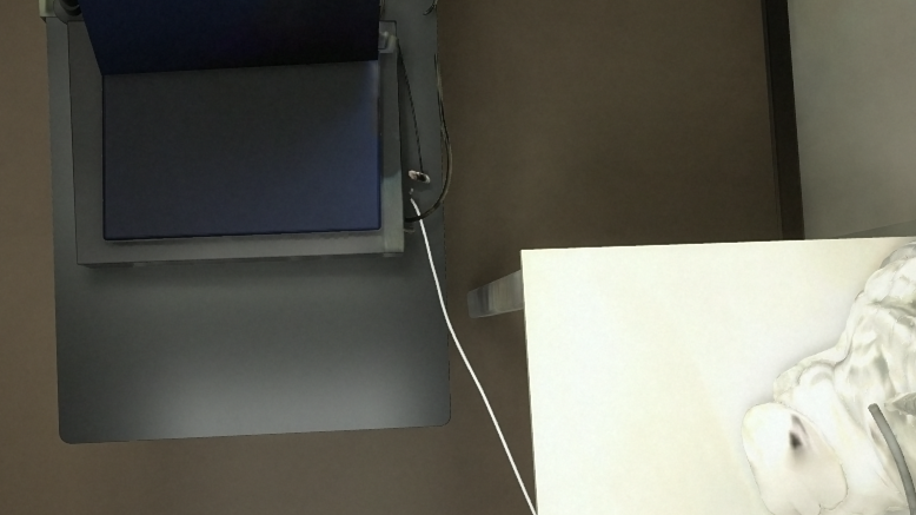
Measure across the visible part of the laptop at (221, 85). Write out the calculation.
Physical span ≈ 39.9 cm
Edges: (102, 90), (380, 79)
Span in pixels = √((380 - 102)² + (90 - 79)²) = 278 px
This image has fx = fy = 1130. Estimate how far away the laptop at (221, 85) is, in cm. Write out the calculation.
Distance = focal length · physical span / span in pixels = 1130 · 39.9 / 278 = 162.2 cm
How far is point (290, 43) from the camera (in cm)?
163.2
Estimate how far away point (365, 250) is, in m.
1.723
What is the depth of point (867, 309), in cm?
169.9
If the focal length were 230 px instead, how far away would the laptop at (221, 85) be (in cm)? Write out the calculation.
Distance = focal length · physical span / span in pixels = 230 · 39.9 / 278 = 33.0 cm
